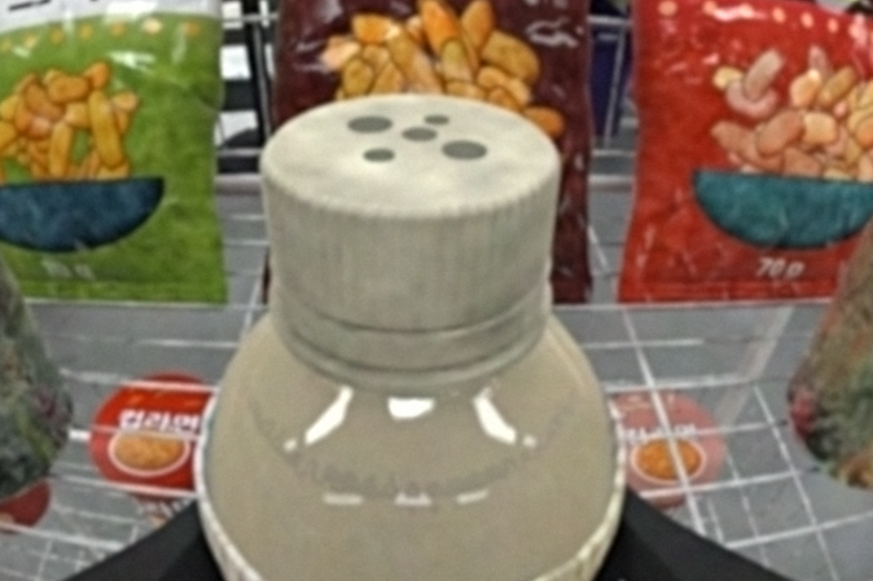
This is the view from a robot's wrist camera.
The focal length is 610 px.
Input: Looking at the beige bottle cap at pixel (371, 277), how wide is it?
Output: 2.7 cm
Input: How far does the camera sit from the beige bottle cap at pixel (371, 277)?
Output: 5.0 cm
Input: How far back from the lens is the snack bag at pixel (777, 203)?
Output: 22.2 cm
